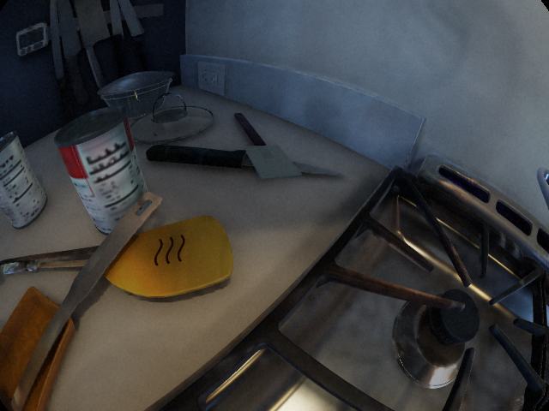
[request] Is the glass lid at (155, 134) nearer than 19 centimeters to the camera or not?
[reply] no
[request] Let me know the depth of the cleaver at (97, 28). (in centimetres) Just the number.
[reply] 32.6
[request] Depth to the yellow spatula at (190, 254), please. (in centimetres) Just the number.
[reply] 17.0
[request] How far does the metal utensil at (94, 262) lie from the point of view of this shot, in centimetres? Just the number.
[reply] 14.9
